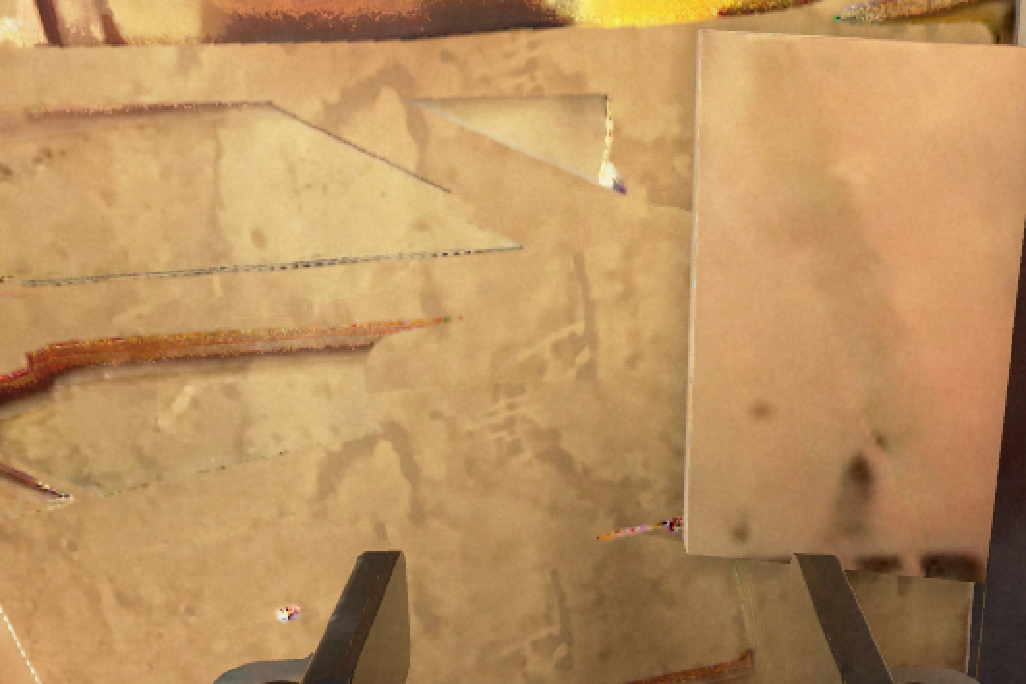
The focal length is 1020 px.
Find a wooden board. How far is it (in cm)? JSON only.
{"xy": [891, 472], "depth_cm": 28.8}
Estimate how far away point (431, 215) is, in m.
0.274
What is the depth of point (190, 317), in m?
0.283
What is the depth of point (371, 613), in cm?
13.8
